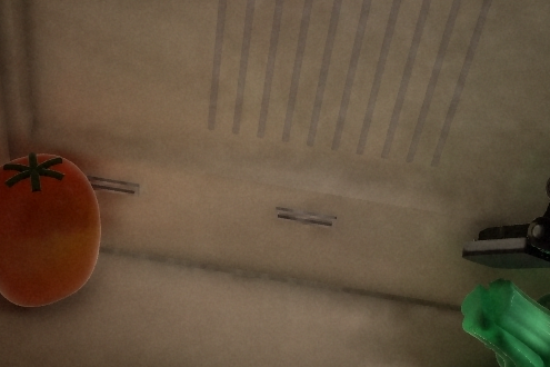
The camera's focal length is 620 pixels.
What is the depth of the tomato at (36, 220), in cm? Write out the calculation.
Physical size ≈ 6.4 cm
Endpoints: (16, 159), (62, 298)
Size in pixels = √((62 - 16)² + (298 - 159)²) = 146 px
Depth = focal length × physical size / size in pixels = 620 × 6.4 / 146 = 27.2 cm
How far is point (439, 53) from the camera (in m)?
0.245
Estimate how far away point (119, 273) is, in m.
0.294
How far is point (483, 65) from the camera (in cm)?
24.5
